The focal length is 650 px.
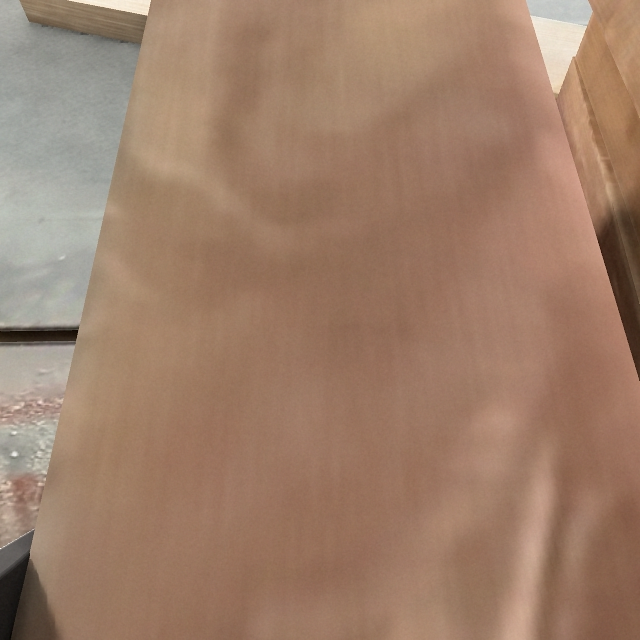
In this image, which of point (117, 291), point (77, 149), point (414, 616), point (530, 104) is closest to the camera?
point (414, 616)

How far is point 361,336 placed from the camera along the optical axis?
0.098 m

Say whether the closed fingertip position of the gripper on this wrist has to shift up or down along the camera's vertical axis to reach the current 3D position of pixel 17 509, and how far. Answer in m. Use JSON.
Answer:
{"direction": "down", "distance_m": 0.063}

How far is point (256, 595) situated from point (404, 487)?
2.3 centimetres

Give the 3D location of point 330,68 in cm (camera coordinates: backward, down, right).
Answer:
(-13.2, -5.1, 0.2)

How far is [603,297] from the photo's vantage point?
0.335ft

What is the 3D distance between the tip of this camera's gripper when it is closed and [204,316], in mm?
42

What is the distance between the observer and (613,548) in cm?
8.2

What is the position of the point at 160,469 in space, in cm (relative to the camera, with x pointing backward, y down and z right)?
(-8.7, 2.0, -2.1)

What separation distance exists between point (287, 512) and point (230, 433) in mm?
14

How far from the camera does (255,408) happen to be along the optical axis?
3.63 inches

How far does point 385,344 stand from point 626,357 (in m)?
0.036

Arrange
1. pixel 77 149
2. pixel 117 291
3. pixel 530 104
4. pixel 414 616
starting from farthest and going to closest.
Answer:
1. pixel 77 149
2. pixel 530 104
3. pixel 117 291
4. pixel 414 616

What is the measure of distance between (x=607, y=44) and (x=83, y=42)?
479 mm

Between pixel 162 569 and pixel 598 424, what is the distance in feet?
0.202

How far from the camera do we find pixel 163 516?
0.276ft

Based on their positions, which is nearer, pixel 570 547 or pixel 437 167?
pixel 570 547

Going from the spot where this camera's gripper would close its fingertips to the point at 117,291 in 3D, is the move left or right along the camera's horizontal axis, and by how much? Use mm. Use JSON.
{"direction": "left", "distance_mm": 37}

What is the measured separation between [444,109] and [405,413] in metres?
0.064

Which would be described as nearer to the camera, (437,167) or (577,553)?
(577,553)

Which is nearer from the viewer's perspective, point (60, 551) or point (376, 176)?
point (60, 551)

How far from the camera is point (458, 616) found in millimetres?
78

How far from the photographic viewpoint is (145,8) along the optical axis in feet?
1.726

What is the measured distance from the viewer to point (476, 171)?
0.382 ft

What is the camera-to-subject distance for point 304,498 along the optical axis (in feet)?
0.280

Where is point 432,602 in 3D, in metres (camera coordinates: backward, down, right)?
(-0.079, 0.034, 0.014)

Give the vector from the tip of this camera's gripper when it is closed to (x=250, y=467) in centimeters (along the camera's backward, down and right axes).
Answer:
(1.0, -1.5, -1.4)
